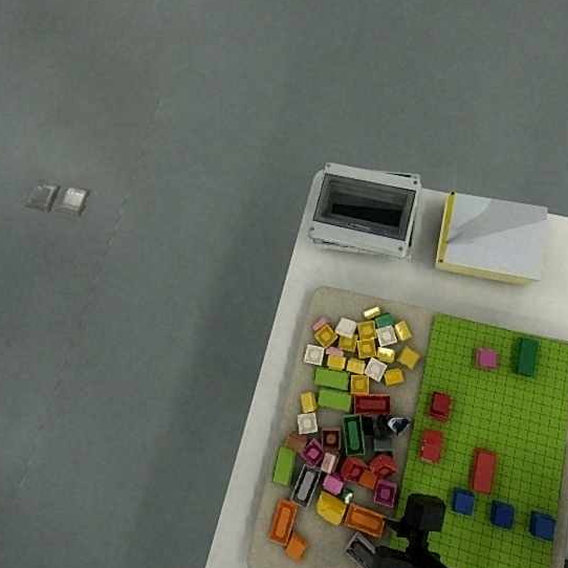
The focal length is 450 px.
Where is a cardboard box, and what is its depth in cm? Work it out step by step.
Position in the image: (505, 239)
Opposite edges: (441, 230), (543, 247)
Size in the image = sqrt((543 - 441)^2 + (247 - 230)^2) = 103 px
Physical size: about 18.6 cm
Distance from the camera = focal length * physical size / size in the image = 450 * 18.6 / 103 = 81.3 cm
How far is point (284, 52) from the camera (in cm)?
195.5
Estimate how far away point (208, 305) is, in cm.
172.8
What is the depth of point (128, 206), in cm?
186.5
